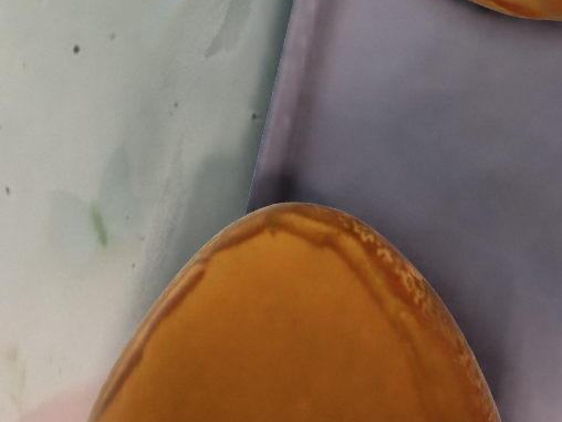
Weighing pixel (39,7) against pixel (439,112) for camera distance, the nearer is pixel (439,112).
Comparing how far pixel (227,20) and pixel (366,95) are from the camera, the nearer is pixel (366,95).
Pixel (474,378) lies at roughly 10.4 centimetres from the camera.
From pixel (366,95) to pixel (126,6) it is 9.8 centimetres.
Out of pixel (518,119) and pixel (126,6), the one further from the camera is pixel (126,6).
Going straight from pixel (439,112) to pixel (474,378) covers 6.7 centimetres.
